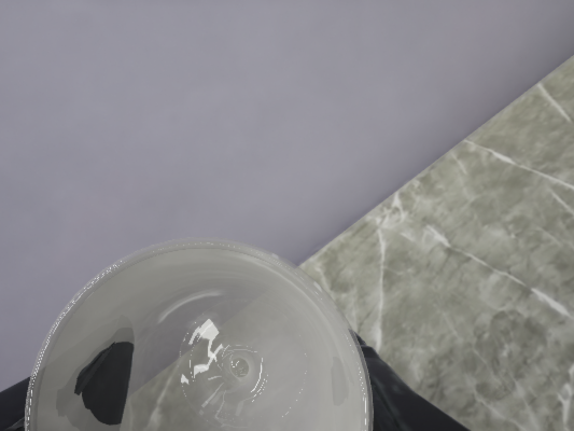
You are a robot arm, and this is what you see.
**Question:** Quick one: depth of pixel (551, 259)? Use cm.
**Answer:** About 45.6 centimetres.

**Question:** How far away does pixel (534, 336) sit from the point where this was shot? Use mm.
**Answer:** About 425 millimetres.

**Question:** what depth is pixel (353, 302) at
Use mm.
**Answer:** About 510 millimetres.

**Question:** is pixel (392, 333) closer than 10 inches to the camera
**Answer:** No.

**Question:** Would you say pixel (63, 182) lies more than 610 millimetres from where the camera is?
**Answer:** No.

